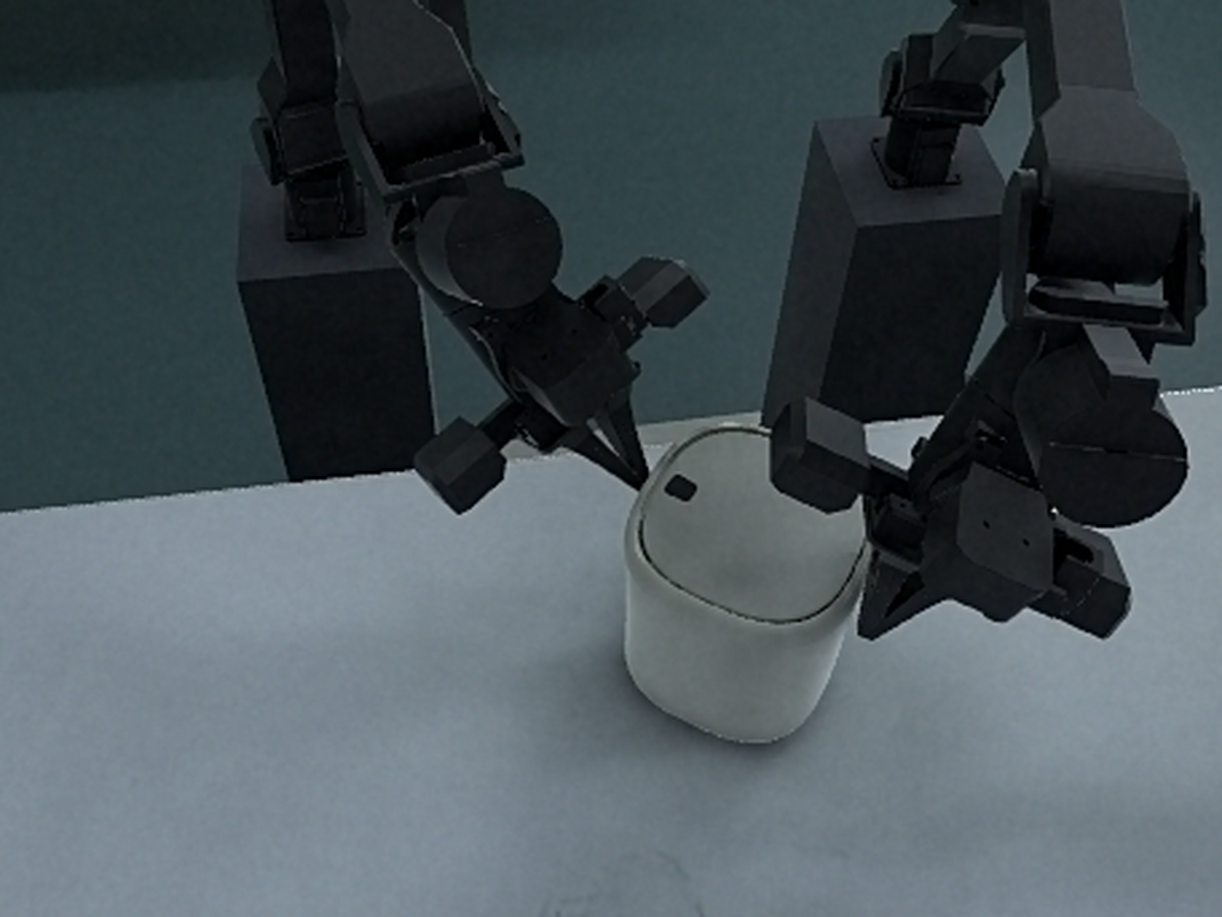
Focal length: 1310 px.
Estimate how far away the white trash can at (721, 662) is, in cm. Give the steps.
Real size ≈ 11.8 cm
Opposite edges: (624, 646), (827, 680)
Size in the image = √((827 - 624)² + (680 - 646)²) = 206 px
Depth = focal length · real size / size in the image = 1310 · 11.8 / 206 = 75.0 cm
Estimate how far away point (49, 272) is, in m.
2.088
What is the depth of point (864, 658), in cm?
81.0
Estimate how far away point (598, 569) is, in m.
0.850
